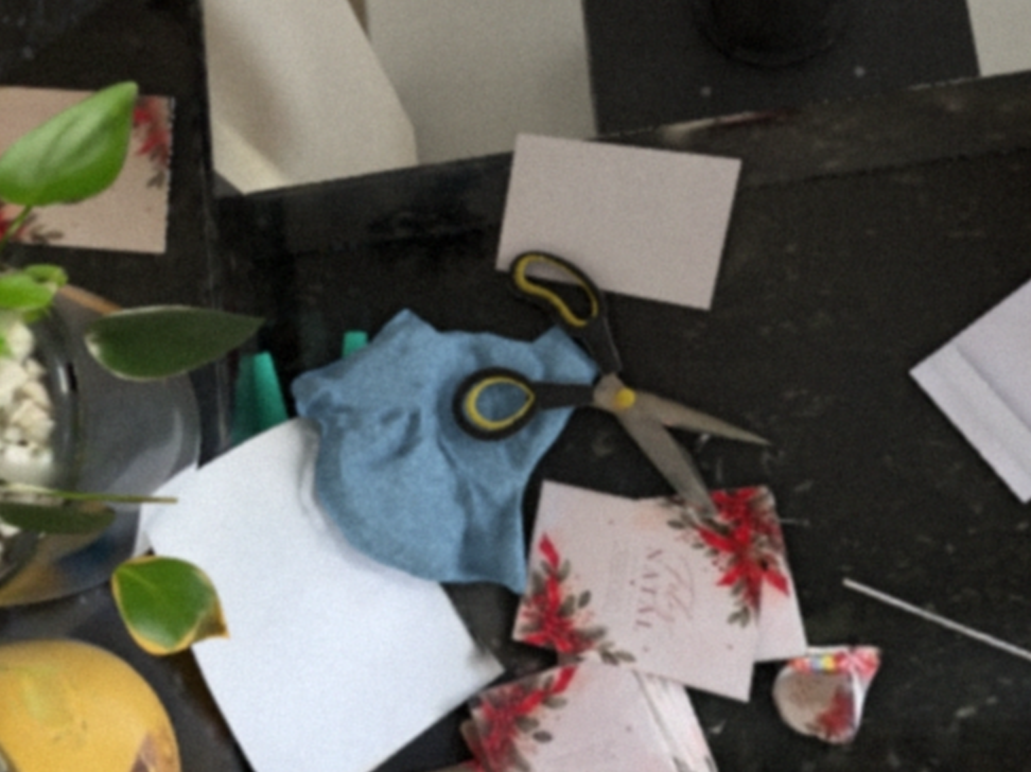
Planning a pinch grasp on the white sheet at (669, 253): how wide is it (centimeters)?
9.9

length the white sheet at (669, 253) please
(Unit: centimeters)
14.9

